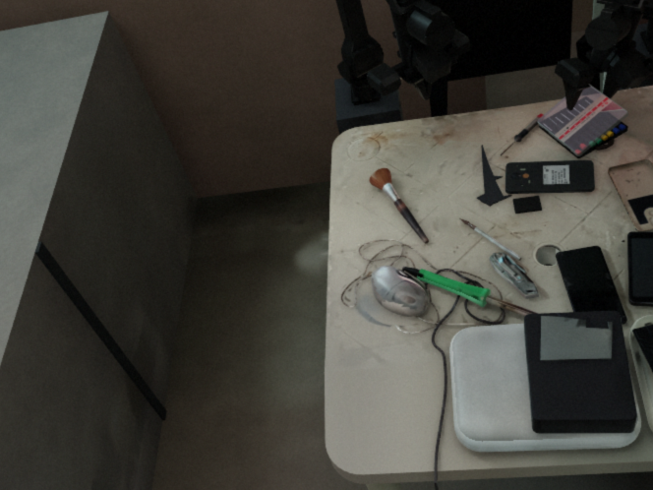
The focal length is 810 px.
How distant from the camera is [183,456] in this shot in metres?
2.137

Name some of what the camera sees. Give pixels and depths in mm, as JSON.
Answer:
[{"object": "screwdriver box", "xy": [557, 124], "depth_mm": 1624}, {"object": "black phone", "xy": [549, 172], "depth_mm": 1569}, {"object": "dark grey box", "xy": [570, 347], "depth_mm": 1240}]

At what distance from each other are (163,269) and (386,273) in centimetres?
106.6

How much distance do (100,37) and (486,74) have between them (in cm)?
98.5

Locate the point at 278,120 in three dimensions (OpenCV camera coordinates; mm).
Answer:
(-147, -377, 2461)

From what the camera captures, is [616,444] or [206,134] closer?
[616,444]

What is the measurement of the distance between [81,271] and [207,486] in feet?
2.172

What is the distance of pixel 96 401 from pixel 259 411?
1.617ft

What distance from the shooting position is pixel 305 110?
2.430m

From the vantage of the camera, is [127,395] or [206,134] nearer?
[127,395]

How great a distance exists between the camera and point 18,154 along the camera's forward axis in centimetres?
185.2

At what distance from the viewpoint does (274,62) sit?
7.517 feet

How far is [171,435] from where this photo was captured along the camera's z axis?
2.183m

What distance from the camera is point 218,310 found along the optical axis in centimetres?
242.0

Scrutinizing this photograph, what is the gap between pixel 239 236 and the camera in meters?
2.591

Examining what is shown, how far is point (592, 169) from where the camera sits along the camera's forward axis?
1.553m

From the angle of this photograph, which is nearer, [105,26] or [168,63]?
[105,26]

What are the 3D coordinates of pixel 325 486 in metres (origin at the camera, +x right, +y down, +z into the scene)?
(-0.005, 0.600, 2.011)
